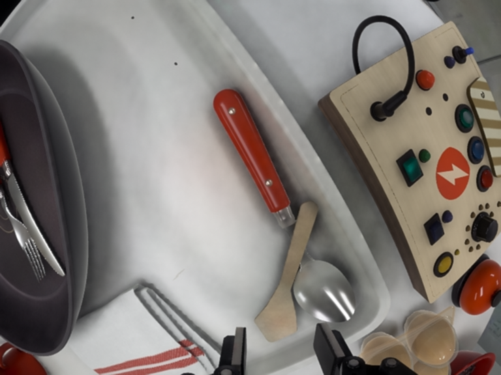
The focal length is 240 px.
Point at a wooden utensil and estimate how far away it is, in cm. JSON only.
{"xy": [275, 325], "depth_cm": 17.7}
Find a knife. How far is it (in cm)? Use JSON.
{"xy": [7, 170], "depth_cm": 15.0}
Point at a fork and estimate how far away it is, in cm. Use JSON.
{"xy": [21, 228], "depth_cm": 16.5}
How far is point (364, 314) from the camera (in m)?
0.17
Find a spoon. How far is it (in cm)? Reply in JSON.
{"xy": [235, 118], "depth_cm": 14.5}
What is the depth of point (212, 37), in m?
0.13
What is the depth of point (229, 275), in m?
0.17
